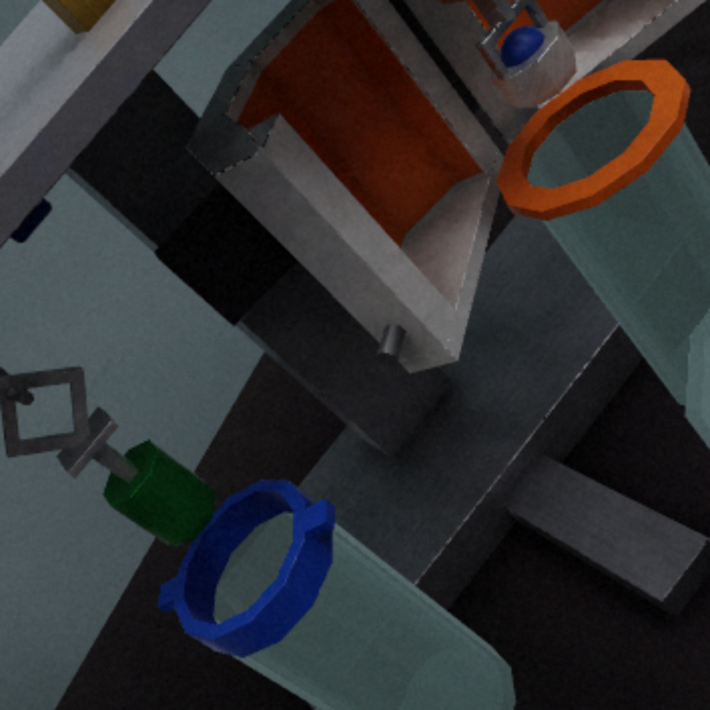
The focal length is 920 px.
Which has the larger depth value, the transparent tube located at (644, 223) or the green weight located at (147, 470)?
transparent tube
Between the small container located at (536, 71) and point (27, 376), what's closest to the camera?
point (27, 376)
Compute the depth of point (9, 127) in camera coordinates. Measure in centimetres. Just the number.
18.7
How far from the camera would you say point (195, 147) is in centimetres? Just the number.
25.0
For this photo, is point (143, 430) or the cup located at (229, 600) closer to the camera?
cup located at (229, 600)
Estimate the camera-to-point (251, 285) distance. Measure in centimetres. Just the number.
25.8
